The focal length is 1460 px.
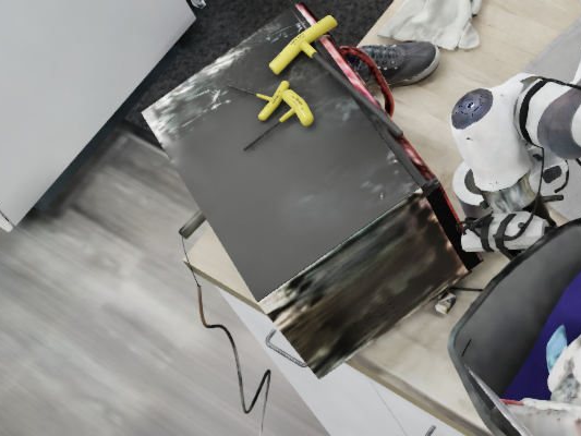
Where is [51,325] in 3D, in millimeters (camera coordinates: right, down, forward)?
(-615, 277, 3765)

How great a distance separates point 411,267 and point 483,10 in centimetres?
64.1

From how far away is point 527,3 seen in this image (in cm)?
266.2

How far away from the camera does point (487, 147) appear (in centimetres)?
207.5

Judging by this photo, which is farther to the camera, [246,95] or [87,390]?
[87,390]

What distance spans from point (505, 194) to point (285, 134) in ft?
1.27

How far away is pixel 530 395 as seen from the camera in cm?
206.8

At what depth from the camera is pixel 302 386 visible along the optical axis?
2.92m

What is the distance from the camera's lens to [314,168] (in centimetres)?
225.5

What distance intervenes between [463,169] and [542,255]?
323 millimetres

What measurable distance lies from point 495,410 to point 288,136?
1.860 ft

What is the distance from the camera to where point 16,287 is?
152.54 inches

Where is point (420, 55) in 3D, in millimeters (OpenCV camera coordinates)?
(234, -293, 2623)

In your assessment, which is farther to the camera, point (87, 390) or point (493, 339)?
point (87, 390)

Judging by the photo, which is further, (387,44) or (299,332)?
(387,44)

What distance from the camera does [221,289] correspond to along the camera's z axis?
2.65m

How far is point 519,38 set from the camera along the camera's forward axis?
262.4 cm
